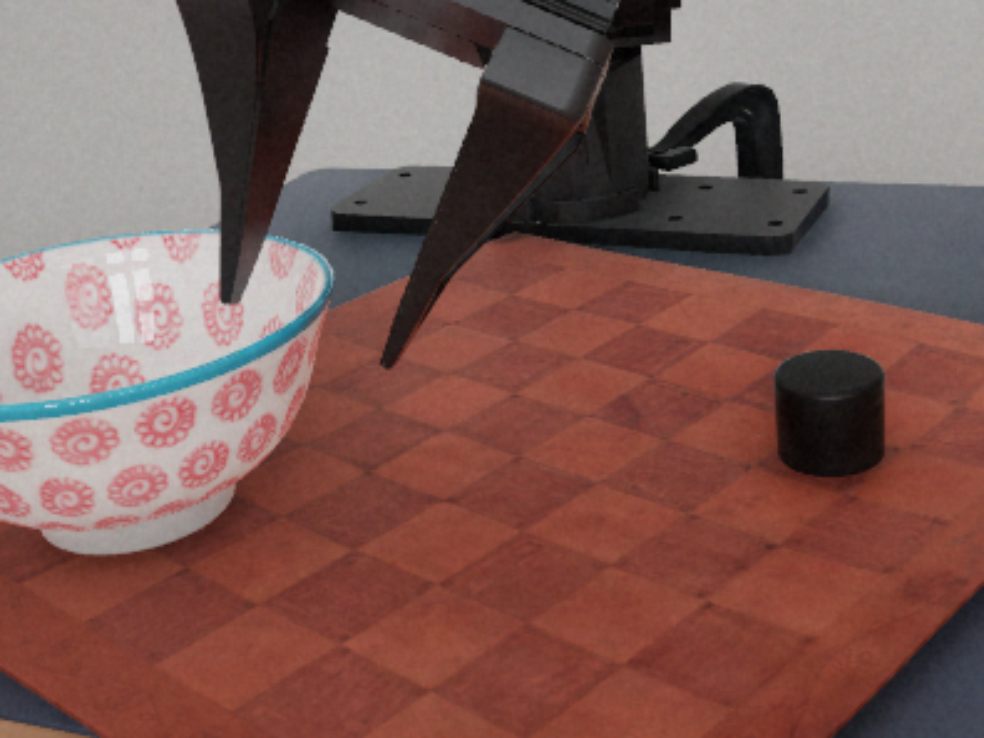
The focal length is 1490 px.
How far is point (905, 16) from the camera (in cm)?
213.7
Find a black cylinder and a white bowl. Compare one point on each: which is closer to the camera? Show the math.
Black cylinder: at (838, 391), depth ≈ 37.9 cm
White bowl: at (78, 418), depth ≈ 32.7 cm
Depths: 32.7 < 37.9
Closer to the camera: white bowl
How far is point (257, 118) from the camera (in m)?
0.330
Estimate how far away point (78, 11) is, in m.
2.141
